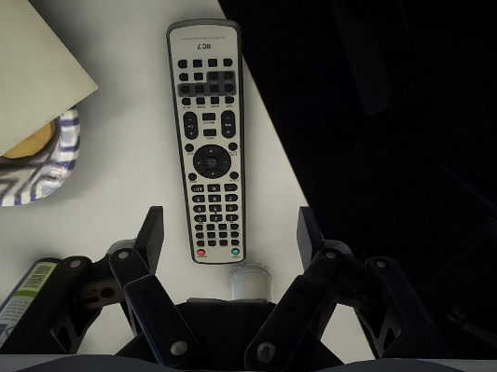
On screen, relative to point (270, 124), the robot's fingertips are lower.
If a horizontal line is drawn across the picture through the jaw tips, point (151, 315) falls below it.
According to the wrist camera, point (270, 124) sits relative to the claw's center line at 0.014 m up.
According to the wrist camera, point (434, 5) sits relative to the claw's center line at 0.090 m up.
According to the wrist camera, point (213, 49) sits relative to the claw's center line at 0.074 m up.
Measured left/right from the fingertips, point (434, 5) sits 0.261 m right.
